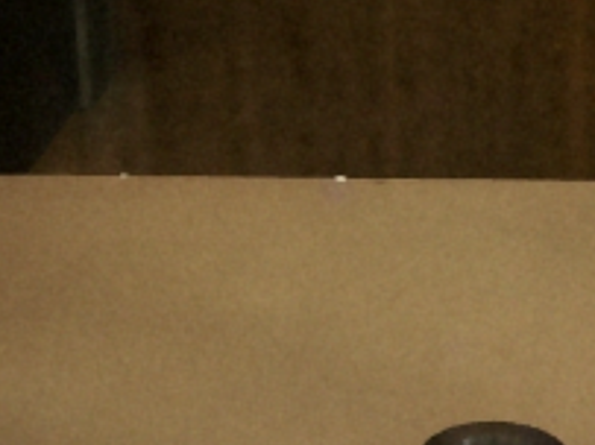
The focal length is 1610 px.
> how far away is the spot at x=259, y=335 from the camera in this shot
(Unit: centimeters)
Looks like 32.4 centimeters.
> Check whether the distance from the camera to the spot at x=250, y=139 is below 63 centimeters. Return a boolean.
False
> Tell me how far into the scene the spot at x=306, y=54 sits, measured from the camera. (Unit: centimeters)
It's roughly 99.0 centimeters from the lens.
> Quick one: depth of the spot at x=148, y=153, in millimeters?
Approximately 1023 millimeters.
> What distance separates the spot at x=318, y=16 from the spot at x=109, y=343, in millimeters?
I'd say 677 millimeters.
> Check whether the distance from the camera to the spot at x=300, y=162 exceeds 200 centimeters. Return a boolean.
False
